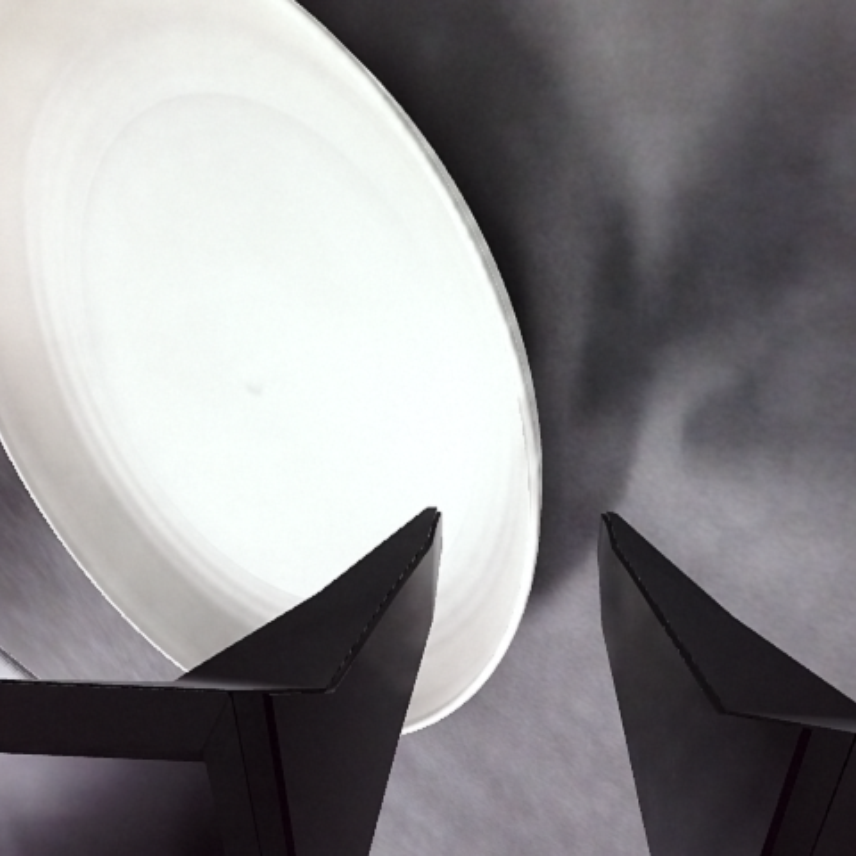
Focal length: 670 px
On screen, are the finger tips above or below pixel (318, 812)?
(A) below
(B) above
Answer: (B)
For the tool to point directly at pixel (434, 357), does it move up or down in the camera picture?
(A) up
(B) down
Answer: (A)
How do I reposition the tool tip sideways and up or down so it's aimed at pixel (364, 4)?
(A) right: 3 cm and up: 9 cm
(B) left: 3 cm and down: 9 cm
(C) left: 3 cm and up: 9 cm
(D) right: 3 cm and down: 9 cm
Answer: (C)
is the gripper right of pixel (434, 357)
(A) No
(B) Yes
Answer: (B)
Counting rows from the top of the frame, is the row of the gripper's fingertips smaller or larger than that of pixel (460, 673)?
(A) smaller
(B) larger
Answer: (A)
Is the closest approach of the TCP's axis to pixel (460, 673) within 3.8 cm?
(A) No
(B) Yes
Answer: (A)
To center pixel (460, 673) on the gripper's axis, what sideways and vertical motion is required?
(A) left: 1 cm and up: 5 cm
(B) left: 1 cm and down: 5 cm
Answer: (B)
